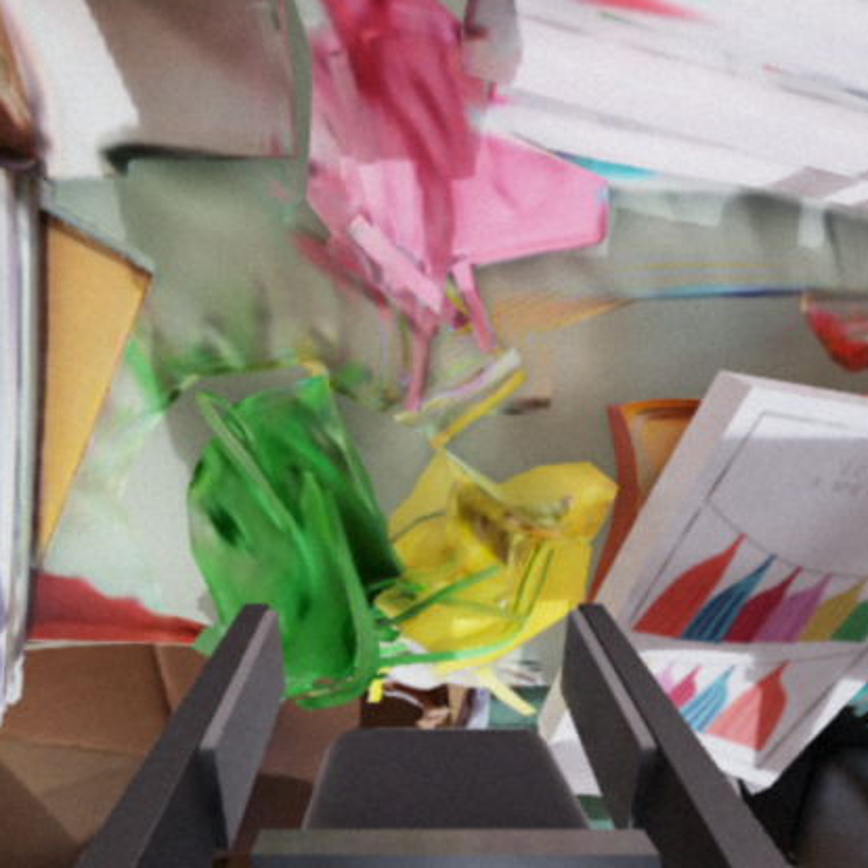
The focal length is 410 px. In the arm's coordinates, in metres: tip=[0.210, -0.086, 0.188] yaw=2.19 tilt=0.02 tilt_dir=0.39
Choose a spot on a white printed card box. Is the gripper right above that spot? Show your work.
White printed card box: at (707, 590)
Spot straight below the gripper: (418, 454)
Gap right in the picture ≈ 0.151 m
Gap up in the picture ≈ -0.051 m
Picture right, in the arm's axes = (cos(yaw), sin(yaw)) = (cos(2.19), sin(2.19)) = (-0.580, 0.814)
Picture up, in the arm's axes = (-sin(yaw), cos(yaw)) = (-0.814, -0.580)
Move = gap right · picture right + gap up · picture up = 0.151 · (-0.580, 0.814) + (-0.051) · (-0.814, -0.580) = (-0.046, 0.152) m
New position = tip + move = (0.210, -0.086) + (-0.046, 0.152) = (0.164, 0.066) m
Distance to move = √((-0.046)² + 0.152²) = 0.159 m
Lined up (within 0.02 m)? 0.159 ≥ 0.02, so no
